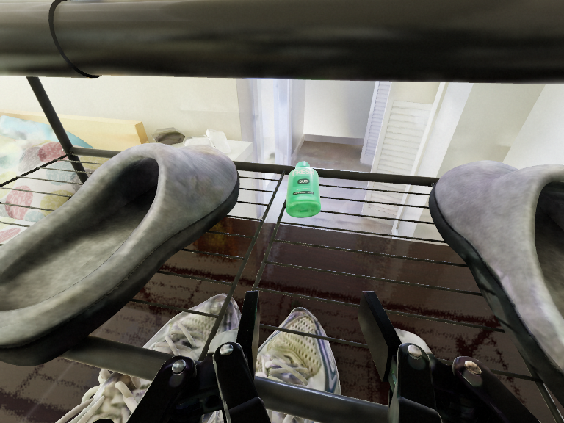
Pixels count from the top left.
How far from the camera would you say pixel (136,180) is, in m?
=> 0.266 meters
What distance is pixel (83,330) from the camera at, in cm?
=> 16.0 centimeters
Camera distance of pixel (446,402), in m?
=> 0.094 meters
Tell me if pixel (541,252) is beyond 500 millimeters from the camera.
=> no
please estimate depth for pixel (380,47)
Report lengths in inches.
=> 1.6 inches
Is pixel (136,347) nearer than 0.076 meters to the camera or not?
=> no
